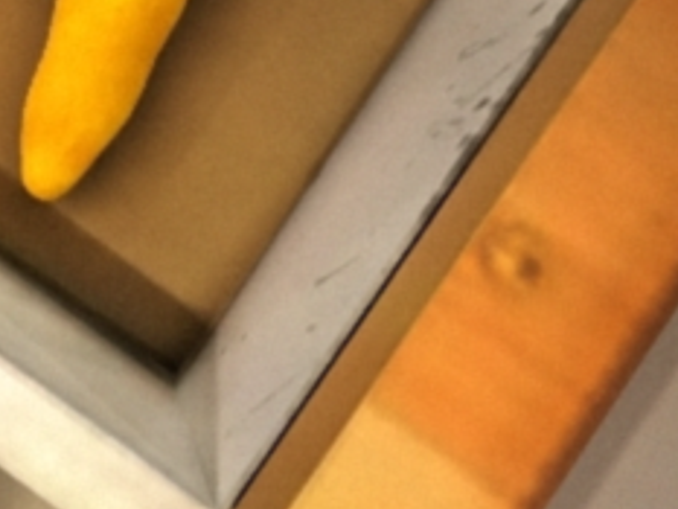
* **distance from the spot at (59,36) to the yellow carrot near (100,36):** 1.1 centimetres
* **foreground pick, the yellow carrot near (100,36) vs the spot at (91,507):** The spot at (91,507)
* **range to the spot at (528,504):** 7.7 centimetres
